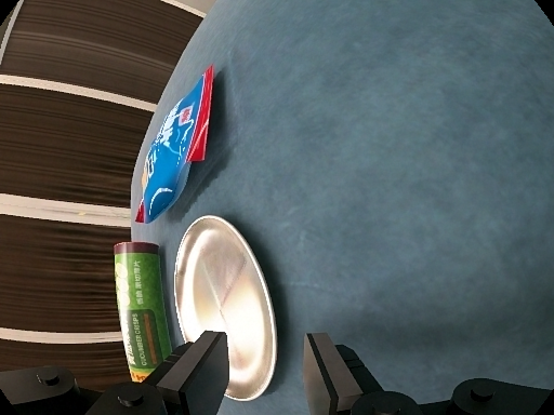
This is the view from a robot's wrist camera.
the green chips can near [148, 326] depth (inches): 9
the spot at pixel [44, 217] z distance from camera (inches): 18
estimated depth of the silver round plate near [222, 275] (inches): 6
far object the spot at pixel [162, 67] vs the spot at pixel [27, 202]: spot at pixel [162, 67]
